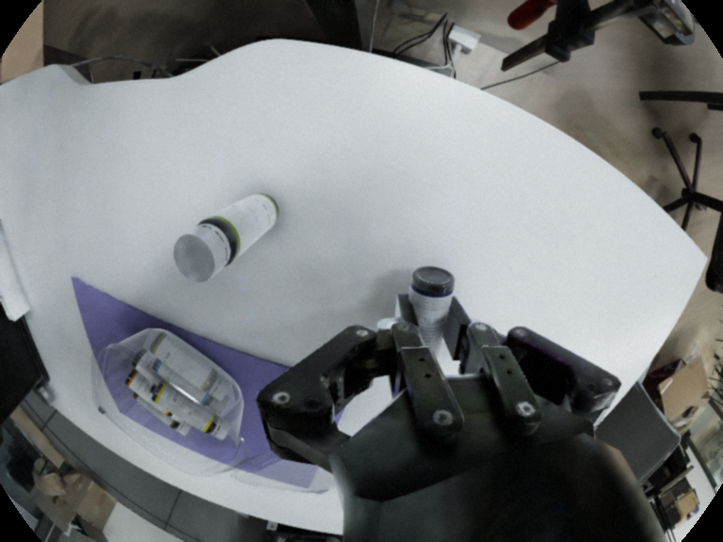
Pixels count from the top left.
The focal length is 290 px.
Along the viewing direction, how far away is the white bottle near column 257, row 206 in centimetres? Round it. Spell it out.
Fourteen centimetres.
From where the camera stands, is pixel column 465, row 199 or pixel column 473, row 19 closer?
Pixel column 465, row 199.
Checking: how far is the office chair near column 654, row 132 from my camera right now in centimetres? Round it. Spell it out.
Sixty-four centimetres.
